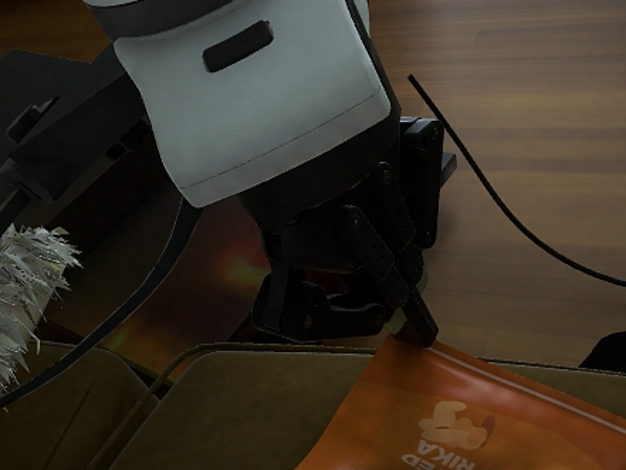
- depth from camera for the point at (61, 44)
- 1991mm
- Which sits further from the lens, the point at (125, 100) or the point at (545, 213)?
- the point at (545, 213)
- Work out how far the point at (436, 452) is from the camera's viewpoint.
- 364mm
